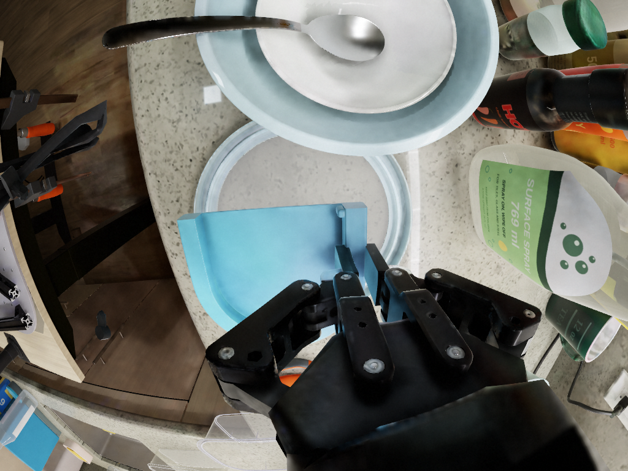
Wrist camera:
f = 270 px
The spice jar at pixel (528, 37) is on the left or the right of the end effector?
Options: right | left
right
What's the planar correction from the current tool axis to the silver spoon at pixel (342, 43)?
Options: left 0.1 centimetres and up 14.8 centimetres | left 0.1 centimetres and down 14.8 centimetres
left 0.1 centimetres and up 14.8 centimetres
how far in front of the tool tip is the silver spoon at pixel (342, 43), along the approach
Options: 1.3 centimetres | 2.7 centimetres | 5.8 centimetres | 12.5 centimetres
5.8 centimetres
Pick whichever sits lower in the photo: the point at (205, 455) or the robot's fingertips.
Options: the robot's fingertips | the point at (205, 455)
the point at (205, 455)
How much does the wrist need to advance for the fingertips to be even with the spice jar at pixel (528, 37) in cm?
2.0 centimetres
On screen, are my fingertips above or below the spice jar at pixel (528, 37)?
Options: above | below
below
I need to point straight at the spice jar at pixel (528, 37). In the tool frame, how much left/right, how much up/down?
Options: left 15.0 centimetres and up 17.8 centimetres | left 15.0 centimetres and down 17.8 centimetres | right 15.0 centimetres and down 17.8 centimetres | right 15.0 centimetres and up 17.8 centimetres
right 15.0 centimetres and up 17.8 centimetres
